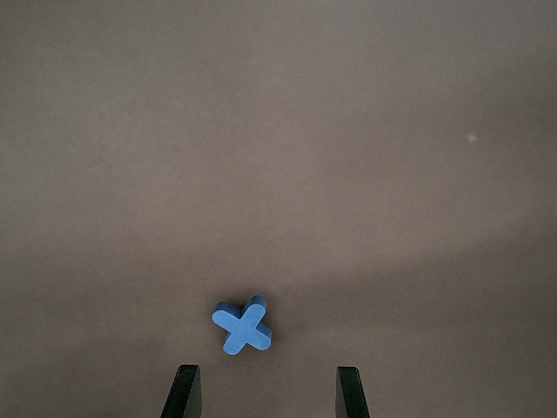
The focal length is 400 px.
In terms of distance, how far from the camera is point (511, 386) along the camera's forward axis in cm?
20.1

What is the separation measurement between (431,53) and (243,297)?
0.13m

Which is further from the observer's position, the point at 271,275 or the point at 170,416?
the point at 271,275

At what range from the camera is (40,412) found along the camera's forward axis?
0.692ft

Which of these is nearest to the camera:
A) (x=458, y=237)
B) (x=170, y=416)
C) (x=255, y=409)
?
(x=170, y=416)

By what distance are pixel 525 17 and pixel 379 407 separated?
187 mm

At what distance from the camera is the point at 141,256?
0.602ft

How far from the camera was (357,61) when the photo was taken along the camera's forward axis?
0.16m

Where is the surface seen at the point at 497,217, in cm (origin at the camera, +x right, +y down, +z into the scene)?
(9.5, 0.4, 17.5)

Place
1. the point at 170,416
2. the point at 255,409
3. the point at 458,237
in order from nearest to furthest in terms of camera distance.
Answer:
the point at 170,416, the point at 458,237, the point at 255,409

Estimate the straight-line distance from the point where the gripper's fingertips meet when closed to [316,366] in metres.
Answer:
0.06

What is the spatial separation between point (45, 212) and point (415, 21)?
173 mm

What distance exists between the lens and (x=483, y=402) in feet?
0.67

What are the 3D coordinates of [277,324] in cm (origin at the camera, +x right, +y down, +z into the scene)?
(0.0, 5.5, 19.3)

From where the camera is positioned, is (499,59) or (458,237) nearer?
(499,59)

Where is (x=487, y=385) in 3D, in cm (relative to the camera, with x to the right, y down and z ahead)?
(10.5, 8.8, 20.1)

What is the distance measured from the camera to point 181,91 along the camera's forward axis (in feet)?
0.53

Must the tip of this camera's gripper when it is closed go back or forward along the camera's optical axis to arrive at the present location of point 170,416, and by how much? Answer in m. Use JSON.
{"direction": "back", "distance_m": 0.030}

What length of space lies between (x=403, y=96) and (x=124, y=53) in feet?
0.36

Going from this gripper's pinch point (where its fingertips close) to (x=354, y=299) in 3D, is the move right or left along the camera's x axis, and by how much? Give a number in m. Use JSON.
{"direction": "right", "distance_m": 0.038}

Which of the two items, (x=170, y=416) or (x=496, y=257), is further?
(x=496, y=257)

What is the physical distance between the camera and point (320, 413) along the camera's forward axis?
208mm

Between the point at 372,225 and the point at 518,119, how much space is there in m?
0.07

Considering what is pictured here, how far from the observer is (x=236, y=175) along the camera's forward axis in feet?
0.56

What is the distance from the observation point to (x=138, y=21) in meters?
0.15

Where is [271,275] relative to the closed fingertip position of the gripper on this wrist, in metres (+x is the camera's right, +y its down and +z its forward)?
(-0.001, -0.035, 0.035)

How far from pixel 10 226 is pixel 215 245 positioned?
0.09 meters
